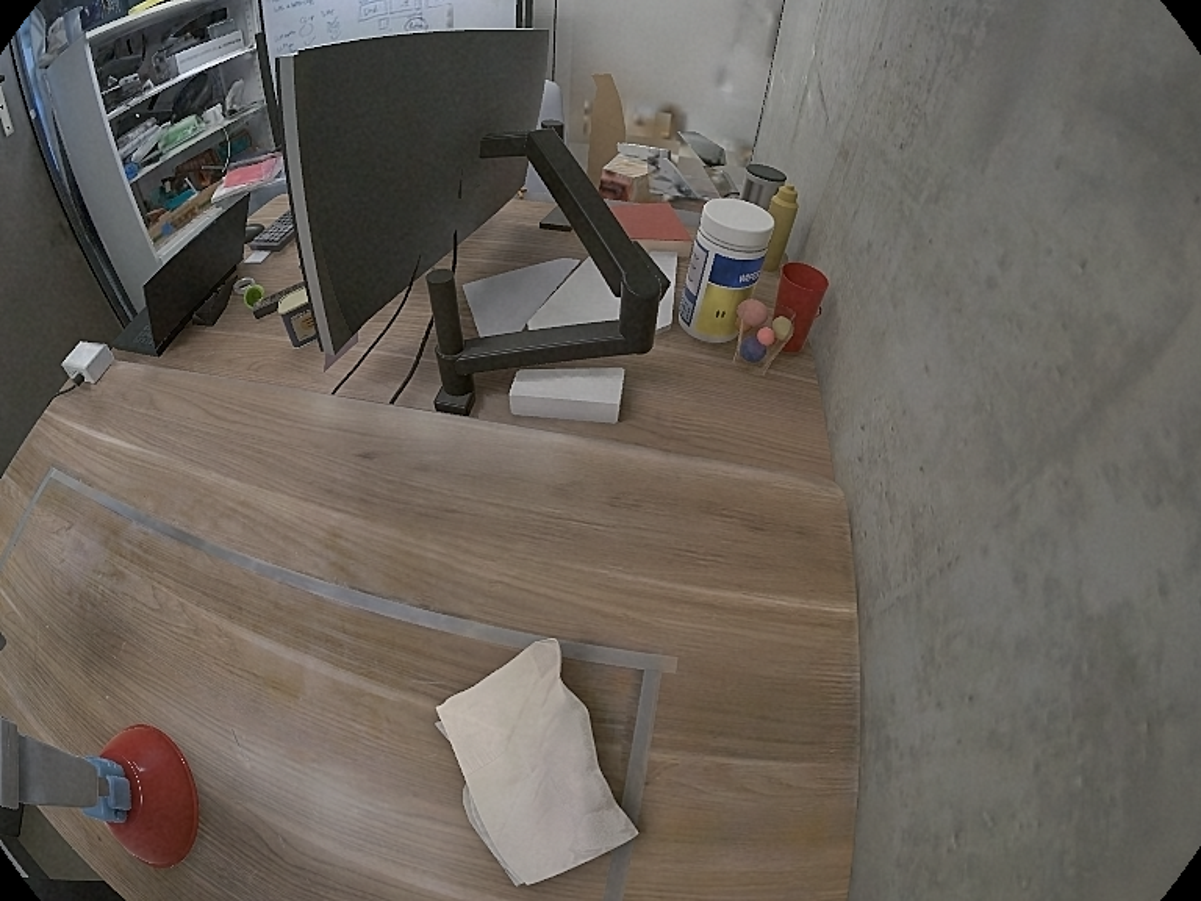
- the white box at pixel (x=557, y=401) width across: 3 inches
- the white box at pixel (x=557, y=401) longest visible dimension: 6 inches
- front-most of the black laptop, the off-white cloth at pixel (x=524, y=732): the off-white cloth
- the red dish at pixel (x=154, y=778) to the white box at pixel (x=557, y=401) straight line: 26 inches
